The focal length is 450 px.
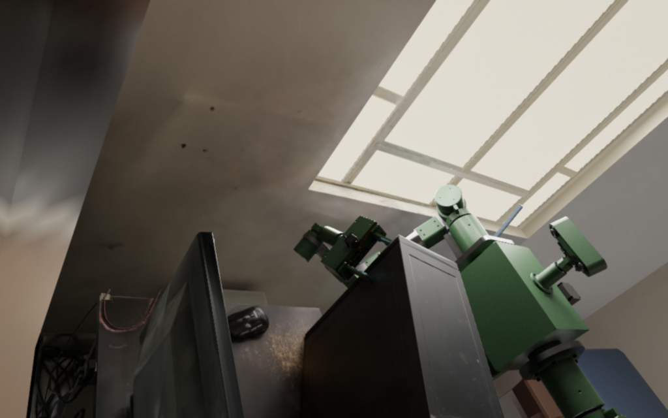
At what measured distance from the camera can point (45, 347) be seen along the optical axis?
59.92 inches

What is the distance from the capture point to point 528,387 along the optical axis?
197.2cm

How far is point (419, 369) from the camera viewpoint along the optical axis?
0.733 meters

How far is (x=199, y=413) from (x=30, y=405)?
1.113m

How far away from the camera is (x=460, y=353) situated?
817mm

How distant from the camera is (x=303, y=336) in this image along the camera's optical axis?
47.34 inches

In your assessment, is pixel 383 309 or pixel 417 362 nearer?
pixel 417 362

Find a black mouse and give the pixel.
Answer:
(247, 317)

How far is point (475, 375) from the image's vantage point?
2.611ft

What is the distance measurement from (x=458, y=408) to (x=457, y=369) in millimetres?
78

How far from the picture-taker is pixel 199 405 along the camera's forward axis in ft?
1.943

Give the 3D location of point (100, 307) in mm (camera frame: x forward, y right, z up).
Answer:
(960, -496, -209)

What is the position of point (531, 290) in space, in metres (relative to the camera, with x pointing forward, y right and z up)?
(1.123, 0.491, -0.203)

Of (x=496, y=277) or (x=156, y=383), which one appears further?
(x=496, y=277)

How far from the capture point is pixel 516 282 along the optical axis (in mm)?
1150

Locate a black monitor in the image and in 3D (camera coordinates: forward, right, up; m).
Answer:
(186, 387), at (0.613, -0.200, -0.241)

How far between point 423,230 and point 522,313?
45.0 centimetres

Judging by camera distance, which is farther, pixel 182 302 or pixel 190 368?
pixel 182 302

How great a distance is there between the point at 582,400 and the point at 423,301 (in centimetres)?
49.0
